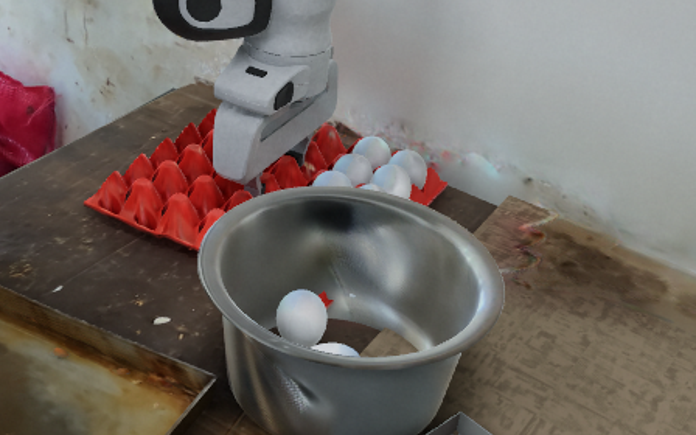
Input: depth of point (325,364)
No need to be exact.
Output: Point (325,364) appears at a camera distance of 72 cm.
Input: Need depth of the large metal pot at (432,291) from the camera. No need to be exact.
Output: From the viewpoint of this photo, the large metal pot at (432,291) is 92 cm away.
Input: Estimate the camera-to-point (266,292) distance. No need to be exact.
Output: The estimated depth of point (266,292) from the camera is 93 cm.
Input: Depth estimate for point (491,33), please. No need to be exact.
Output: In camera coordinates, point (491,33) has a depth of 112 cm.
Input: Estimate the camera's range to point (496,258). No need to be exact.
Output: From the viewpoint of this photo, point (496,258) is 108 cm away.
